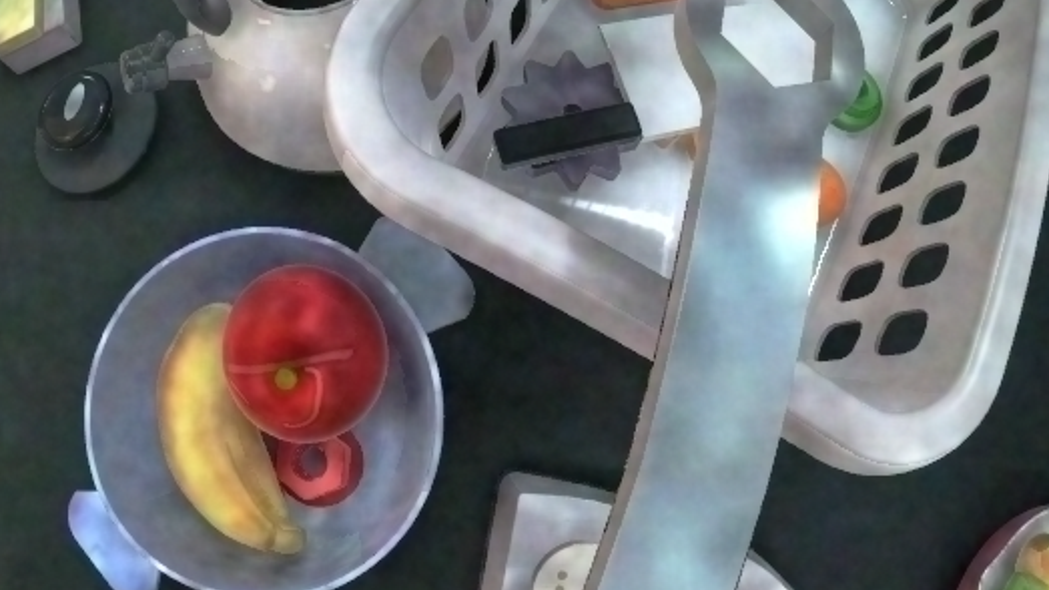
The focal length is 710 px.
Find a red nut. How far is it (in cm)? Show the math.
Pixel: (343, 472)
Endpoints: (277, 477), (365, 464)
Apparent span = √((365 − 277)² + (477 − 464)²) = 89 px
Actual span ≈ 3.3 cm
Depth = focal length × actual span / apparent span = 710 × 3.3 / 89 = 26.3 cm
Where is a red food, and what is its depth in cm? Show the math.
Pixel: (305, 330)
Endpoints: (304, 265), (304, 443)
Apparent span = 443 − 265 = 178 px
Actual span ≈ 5.6 cm
Depth = focal length × actual span / apparent span = 710 × 5.6 / 178 = 22.3 cm
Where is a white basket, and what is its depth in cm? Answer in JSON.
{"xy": [584, 255], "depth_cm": 16.0}
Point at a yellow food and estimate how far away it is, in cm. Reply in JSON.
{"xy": [201, 414], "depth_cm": 22.6}
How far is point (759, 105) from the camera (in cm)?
11.2
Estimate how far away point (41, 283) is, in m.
0.272
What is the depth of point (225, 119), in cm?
25.1
